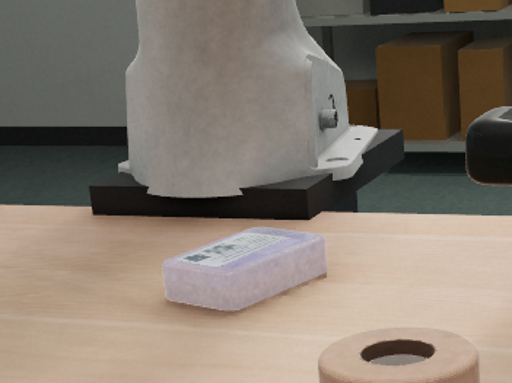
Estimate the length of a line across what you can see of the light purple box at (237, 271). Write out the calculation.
Physical span ≈ 9.8 cm
Edges: (166, 298), (325, 238)
Span in pixels = √((325 - 166)² + (298 - 238)²) = 170 px
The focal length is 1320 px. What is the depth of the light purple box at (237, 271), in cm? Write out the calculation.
Distance = focal length · physical span / span in pixels = 1320 · 9.8 / 170 = 76.1 cm
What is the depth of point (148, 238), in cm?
87.9
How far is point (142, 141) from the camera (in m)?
0.94
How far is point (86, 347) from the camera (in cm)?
67.7
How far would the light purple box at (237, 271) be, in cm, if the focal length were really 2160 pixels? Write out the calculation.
Distance = focal length · physical span / span in pixels = 2160 · 9.8 / 170 = 124.5 cm
